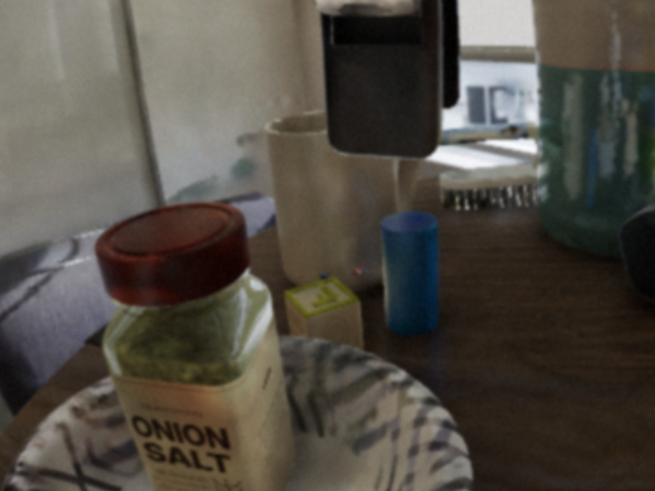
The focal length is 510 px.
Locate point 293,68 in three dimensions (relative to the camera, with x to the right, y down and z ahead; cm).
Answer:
(-11.5, -61.6, 170.7)

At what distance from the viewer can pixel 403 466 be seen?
15.8cm

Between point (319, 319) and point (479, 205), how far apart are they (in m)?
0.241

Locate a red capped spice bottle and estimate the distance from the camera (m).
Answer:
(205, 464), 0.142 m

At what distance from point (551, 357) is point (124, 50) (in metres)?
1.510

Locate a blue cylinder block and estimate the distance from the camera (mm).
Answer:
[416,267], 250 mm

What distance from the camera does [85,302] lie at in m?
1.186

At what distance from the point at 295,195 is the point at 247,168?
58.35 inches

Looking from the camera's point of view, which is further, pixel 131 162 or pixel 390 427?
pixel 131 162

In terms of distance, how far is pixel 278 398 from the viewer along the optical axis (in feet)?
0.537

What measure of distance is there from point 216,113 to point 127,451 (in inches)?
60.87

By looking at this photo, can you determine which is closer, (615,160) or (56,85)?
(615,160)

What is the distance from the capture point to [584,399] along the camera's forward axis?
7.96 inches

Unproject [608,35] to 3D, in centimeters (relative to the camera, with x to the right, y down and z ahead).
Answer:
(17.2, -12.1, 25.7)

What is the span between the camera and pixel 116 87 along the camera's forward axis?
1413 millimetres

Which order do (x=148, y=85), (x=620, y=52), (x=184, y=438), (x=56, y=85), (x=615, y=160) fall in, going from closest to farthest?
(x=184, y=438)
(x=620, y=52)
(x=615, y=160)
(x=56, y=85)
(x=148, y=85)

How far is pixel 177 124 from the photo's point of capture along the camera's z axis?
1.553m

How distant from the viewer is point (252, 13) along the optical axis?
1566 millimetres

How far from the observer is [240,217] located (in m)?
0.138
